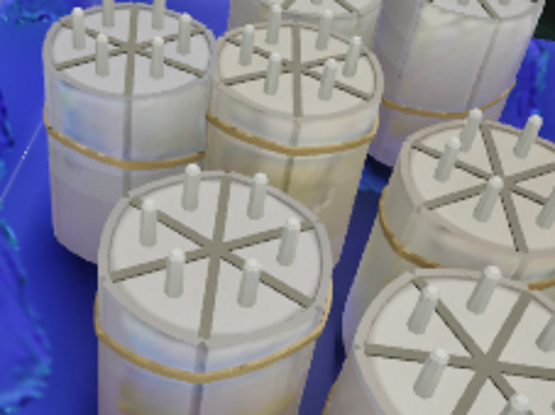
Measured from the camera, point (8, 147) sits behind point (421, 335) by 10 centimetres.
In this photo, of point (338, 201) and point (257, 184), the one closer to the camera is point (257, 184).
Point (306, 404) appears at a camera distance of 18 centimetres.
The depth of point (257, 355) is 12 centimetres.
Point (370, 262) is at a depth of 16 centimetres.
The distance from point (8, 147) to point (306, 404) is 12 centimetres.
